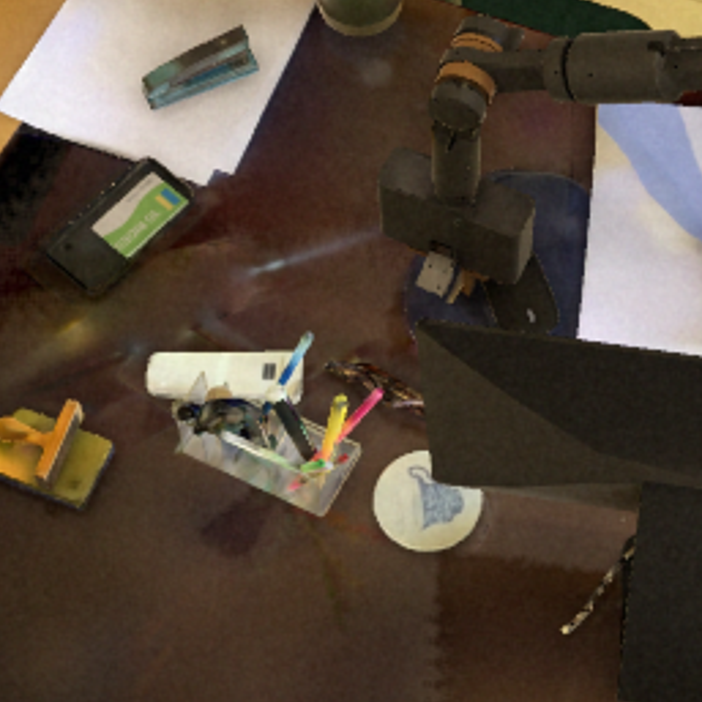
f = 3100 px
<question>Camera-to-teal stapler at (233, 53) range? [cm] Number only.</question>
<answer>305</answer>
<question>At what distance from the camera does the black container at (99, 263) appear? [cm] Number only.</question>
<answer>299</answer>
<question>I want to know how far the spot at (523, 637) is from the camera. [cm] Number only.</question>
<answer>279</answer>
<question>What's the distance to the spot at (143, 326) from the camera position? [cm] Number only.</question>
<answer>296</answer>
